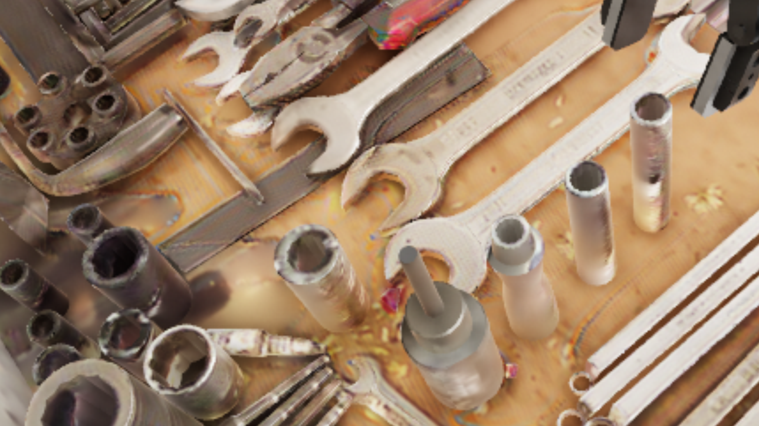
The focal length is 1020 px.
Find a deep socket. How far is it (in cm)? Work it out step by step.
Position in the image: (312, 262)
Edges: (299, 297), (349, 259)
Apparent size = √((349 − 299)² + (297 − 259)²) = 63 px
Physical size ≈ 2.8 cm
Depth = focal length × physical size / apparent size = 1020 × 2.8 / 63 = 45.3 cm
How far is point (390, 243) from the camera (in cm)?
51.6
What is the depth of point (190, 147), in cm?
57.3
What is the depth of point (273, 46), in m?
0.601
